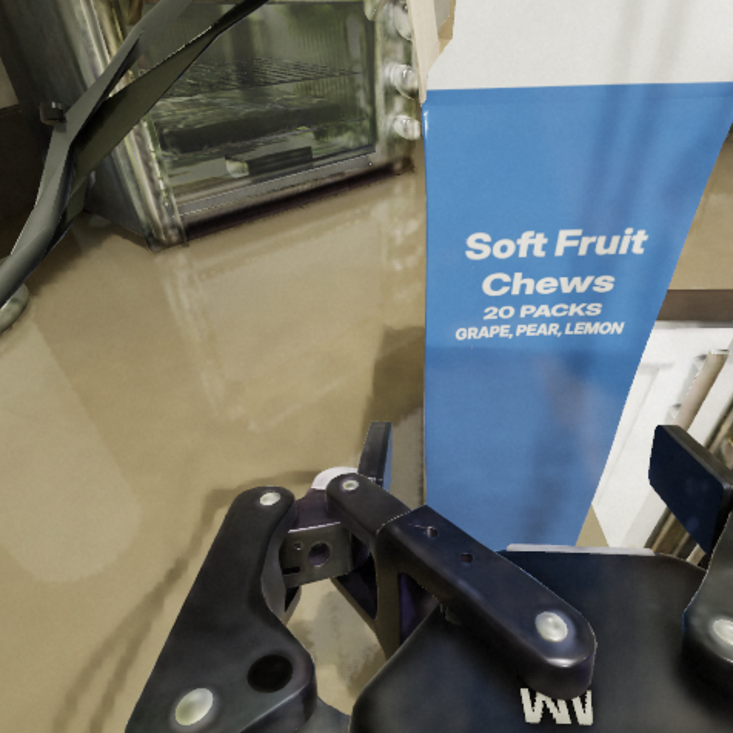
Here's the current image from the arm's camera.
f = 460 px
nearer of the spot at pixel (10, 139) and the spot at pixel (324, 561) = the spot at pixel (324, 561)
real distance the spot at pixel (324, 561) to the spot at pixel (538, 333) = 7.4 centimetres
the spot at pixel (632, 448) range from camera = 59.7 centimetres
